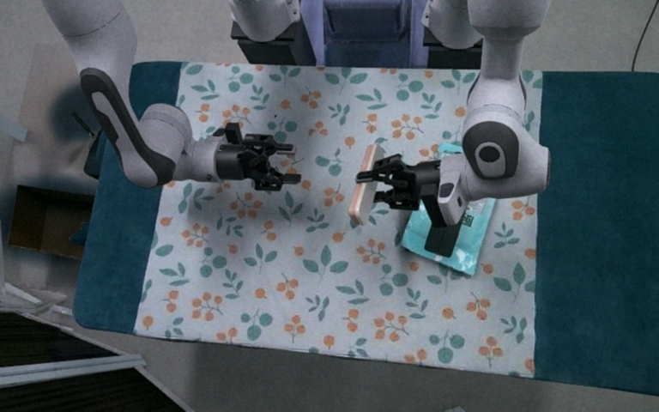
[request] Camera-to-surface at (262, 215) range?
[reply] The range from the camera to the surface at (262, 215) is 1.23 m.
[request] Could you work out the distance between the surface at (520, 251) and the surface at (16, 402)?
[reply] Going straight from the surface at (520, 251) to the surface at (16, 402) covers 1.23 m.
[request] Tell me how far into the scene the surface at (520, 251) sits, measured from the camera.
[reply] The camera is separated from the surface at (520, 251) by 1.13 m.
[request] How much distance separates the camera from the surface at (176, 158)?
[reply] The picture puts the surface at (176, 158) at a depth of 0.99 m.
